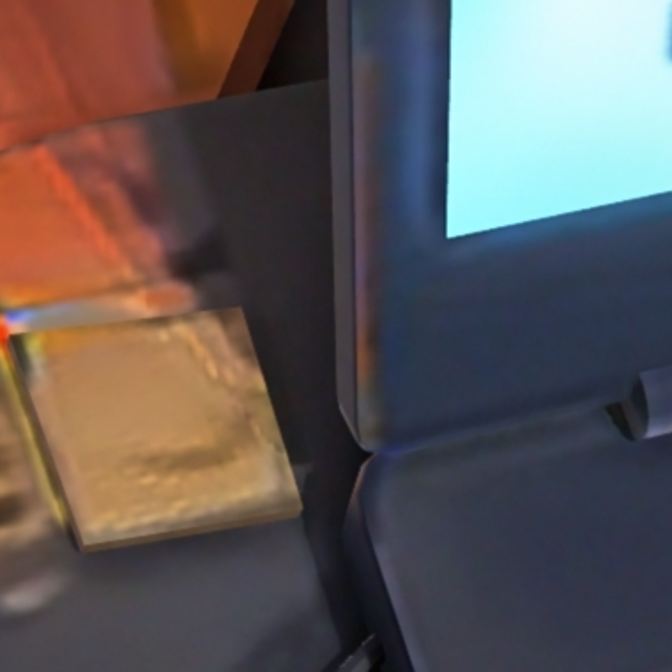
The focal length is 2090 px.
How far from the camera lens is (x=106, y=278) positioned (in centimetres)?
23.4

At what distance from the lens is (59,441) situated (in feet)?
0.726

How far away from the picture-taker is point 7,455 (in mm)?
223

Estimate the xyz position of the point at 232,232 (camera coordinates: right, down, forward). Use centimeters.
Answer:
(-1.2, -1.2, 23.9)

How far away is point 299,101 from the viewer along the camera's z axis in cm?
24.8

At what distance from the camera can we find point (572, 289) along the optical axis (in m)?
0.204

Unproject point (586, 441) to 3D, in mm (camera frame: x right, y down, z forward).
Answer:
(26, 11, 218)

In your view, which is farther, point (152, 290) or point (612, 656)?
point (152, 290)

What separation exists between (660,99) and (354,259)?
3.2 cm

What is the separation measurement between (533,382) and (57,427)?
2.01 inches

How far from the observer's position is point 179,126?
0.802 ft

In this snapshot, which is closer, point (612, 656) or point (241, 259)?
point (612, 656)

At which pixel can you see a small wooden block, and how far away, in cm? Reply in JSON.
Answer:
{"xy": [177, 395], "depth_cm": 22.5}

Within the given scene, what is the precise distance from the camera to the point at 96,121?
0.801 ft

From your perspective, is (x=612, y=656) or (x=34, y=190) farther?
(x=34, y=190)

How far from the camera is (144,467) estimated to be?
221 millimetres

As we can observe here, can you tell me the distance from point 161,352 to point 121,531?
21mm

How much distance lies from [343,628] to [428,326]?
1.47 inches
